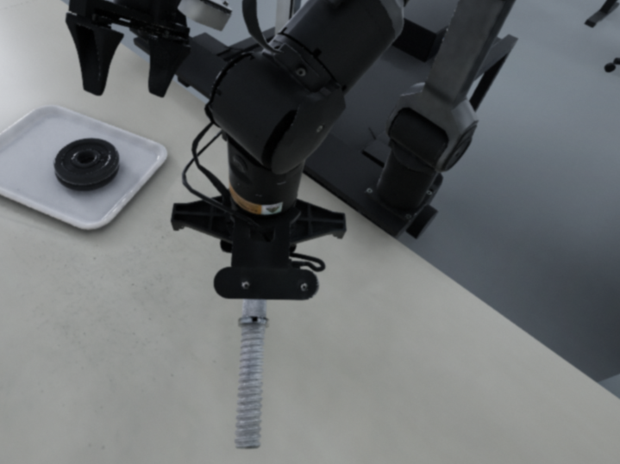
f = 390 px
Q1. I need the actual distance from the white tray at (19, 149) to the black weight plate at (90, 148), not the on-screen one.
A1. approx. 12.7 centimetres

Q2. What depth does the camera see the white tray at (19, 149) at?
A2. approx. 62.4 centimetres

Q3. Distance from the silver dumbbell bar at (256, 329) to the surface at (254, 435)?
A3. approx. 9.3 centimetres

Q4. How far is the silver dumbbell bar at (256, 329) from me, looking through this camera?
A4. approx. 40.1 centimetres

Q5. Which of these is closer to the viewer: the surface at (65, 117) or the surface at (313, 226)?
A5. the surface at (313, 226)

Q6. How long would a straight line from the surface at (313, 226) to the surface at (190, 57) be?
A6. approx. 59.0 centimetres

